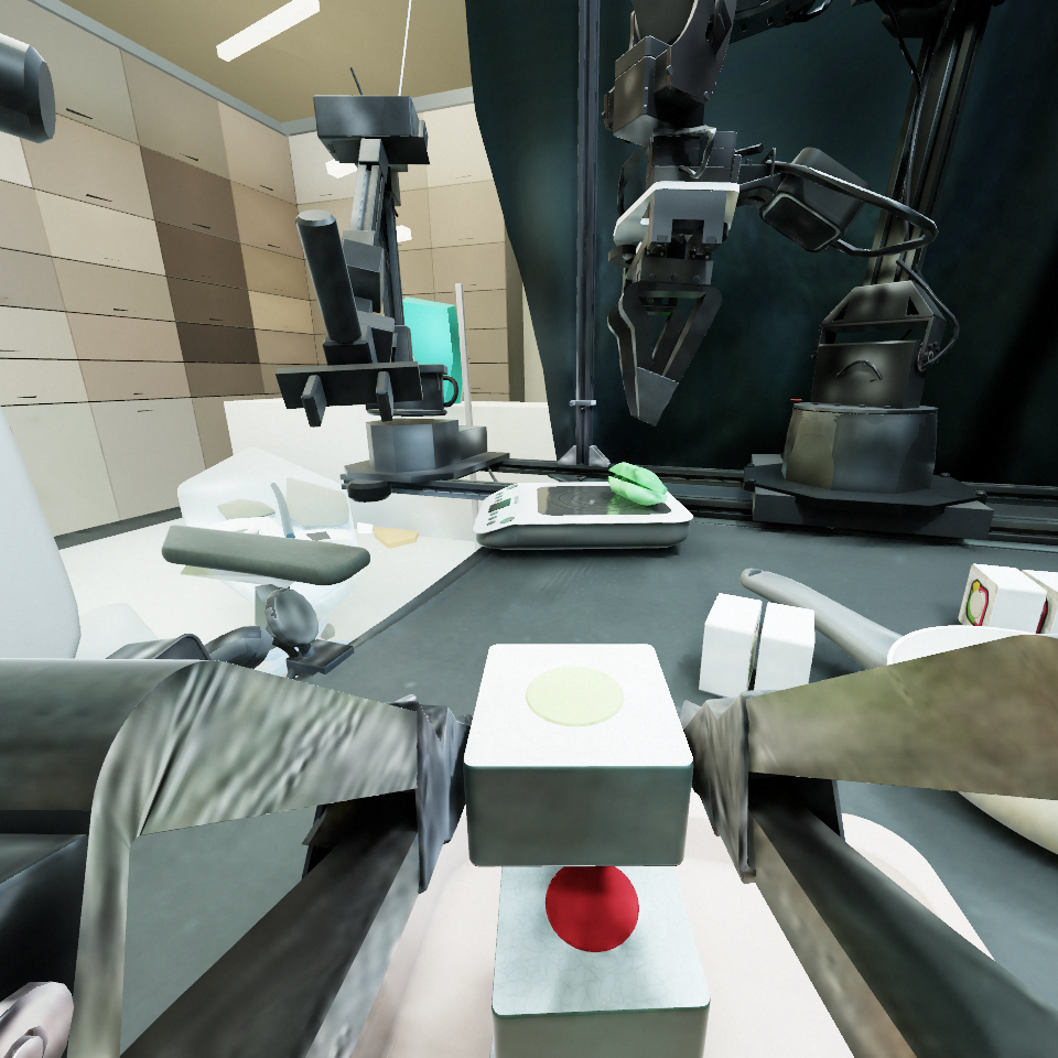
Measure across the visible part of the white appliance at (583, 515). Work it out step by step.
Actual size: about 18.6 cm
Endpoints: (476, 517), (691, 514)
Size in the image = sqrt((691 - 476)^2 + (517 - 514)^2) = 215 px
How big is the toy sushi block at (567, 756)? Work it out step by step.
Actual size: about 3.6 cm
Endpoints: (464, 756), (691, 756)
Size in the image = 691 - 464 = 227 px
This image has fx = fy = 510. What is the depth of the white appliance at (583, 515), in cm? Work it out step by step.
Depth = focal length * actual size / size in the image = 510 * 18.6 / 215 = 44.1 cm
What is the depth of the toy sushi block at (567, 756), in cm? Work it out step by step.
Depth = focal length * actual size / size in the image = 510 * 3.6 / 227 = 8.1 cm
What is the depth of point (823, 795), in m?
0.072
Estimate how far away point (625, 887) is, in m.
0.104
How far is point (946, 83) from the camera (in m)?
0.435
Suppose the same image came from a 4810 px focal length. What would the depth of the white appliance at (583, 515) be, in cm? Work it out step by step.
Depth = focal length * actual size / size in the image = 4810 * 18.6 / 215 = 416.1 cm
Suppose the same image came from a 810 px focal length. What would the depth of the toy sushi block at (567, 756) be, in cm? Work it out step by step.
Depth = focal length * actual size / size in the image = 810 * 3.6 / 227 = 12.8 cm
